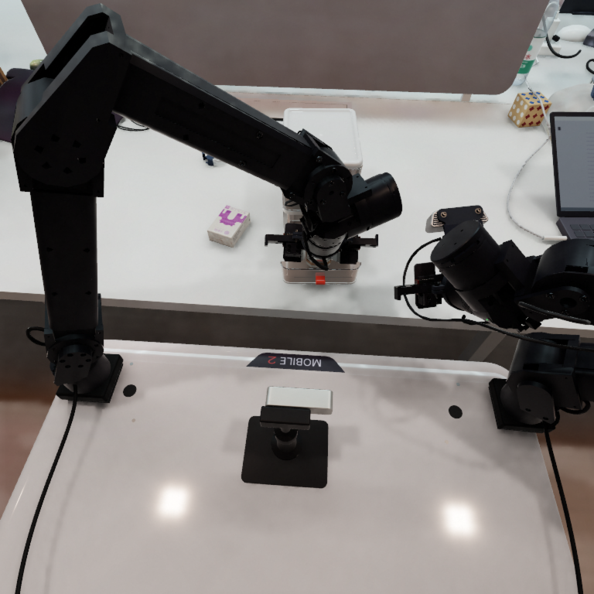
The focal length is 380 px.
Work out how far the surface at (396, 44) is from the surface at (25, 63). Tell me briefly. Just about 1077 millimeters.
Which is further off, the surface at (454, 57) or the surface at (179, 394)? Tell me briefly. It's the surface at (454, 57).
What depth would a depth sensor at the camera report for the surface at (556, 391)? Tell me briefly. It's about 430 millimeters away.
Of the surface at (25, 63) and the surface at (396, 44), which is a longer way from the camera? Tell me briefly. The farther one is the surface at (25, 63).
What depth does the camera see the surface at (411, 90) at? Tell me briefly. It's about 1014 millimeters away.
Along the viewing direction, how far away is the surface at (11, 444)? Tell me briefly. It's roughly 1231 millimeters from the lens.
